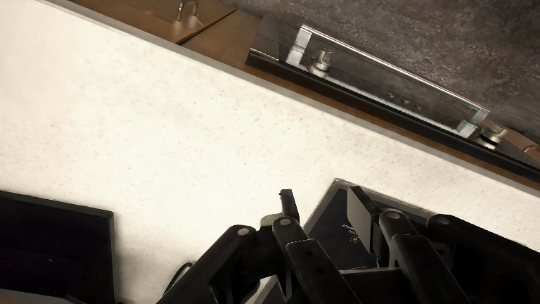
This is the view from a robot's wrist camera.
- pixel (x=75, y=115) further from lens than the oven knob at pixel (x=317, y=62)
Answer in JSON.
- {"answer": false}
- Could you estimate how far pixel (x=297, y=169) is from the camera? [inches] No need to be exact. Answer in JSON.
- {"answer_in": 13}
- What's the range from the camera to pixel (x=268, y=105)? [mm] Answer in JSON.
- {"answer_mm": 287}
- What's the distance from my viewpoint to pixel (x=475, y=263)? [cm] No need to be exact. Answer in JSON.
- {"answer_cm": 11}
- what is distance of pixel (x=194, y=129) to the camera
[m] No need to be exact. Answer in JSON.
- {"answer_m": 0.30}
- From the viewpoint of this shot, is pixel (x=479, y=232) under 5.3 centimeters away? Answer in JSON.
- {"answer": false}
